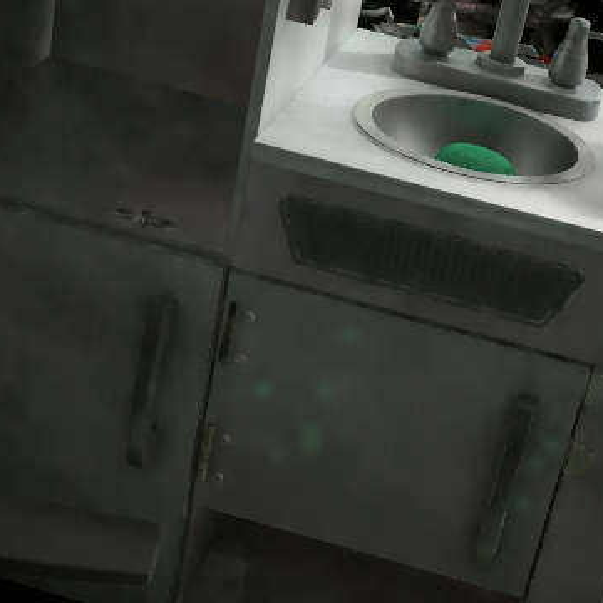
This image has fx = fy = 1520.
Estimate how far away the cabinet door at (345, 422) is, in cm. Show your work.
Real size ≈ 23.7 cm
Opposite edges: (211, 386), (555, 480)
Size in the image = √((555 − 211)² + (480 − 386)²) = 357 px
Depth = focal length × real size ÷ size in the image = 1520 × 23.7 ÷ 357 = 100.9 cm
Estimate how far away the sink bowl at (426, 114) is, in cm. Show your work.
Real size ≈ 16.6 cm
Opposite edges: (353, 111), (594, 160)
Size in the image = √((594 − 353)² + (160 − 111)²) = 246 px
Depth = focal length × real size ÷ size in the image = 1520 × 16.6 ÷ 246 = 102.6 cm
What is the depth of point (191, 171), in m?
1.102
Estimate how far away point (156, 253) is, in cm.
98.7
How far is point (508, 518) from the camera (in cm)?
101.8
